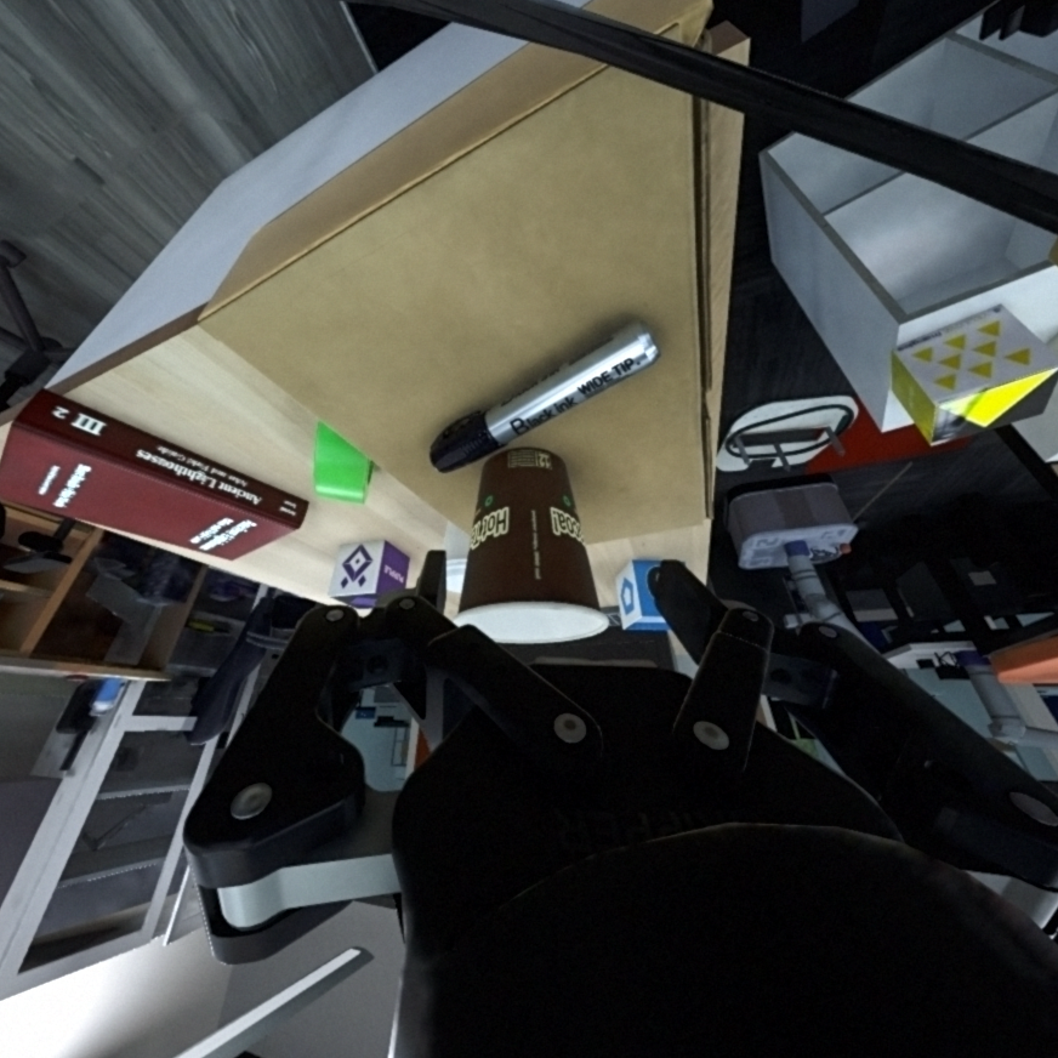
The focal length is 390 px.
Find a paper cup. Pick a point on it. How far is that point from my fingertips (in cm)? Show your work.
Where the fingertips would meet: pixel (549, 564), depth: about 17.1 cm
Paper cup: pixel (549, 556), depth: about 20.5 cm
Forward = object depth - fingertip depth = 20.5 - 17.1 = 3.4 cm
Right of the fingertips: about 0.5 cm
Down from the fingertips: about 0.3 cm
Straight-line distance = sqrt(forward^2 + right^2 + down^2) = sqrt(3.4^2 + 0.5^2 + 0.3^2) = 3.4 cm
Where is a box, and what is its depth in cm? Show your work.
Location: (963, 369)
Edges: (956, 321), (998, 426)
Size in the image = sqrt((998 - 956)^2 + (426 - 321)^2) = 113 px
True size: about 16.5 cm
Depth = focal length * true size / size in the image = 390 * 16.5 / 113 = 56.9 cm
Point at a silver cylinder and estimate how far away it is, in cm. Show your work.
Location: (609, 369)
Edges: (492, 435), (653, 335)
Size in the image = sqrt((653 - 492)^2 + (435 - 335)^2) = 190 px
True size: about 9.0 cm
Depth = focal length * true size / size in the image = 390 * 9.0 / 190 = 18.5 cm
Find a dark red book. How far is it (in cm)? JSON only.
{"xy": [159, 488], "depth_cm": 39.5}
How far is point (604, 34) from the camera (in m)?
0.07
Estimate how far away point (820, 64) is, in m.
0.76
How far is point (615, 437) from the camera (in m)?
0.24
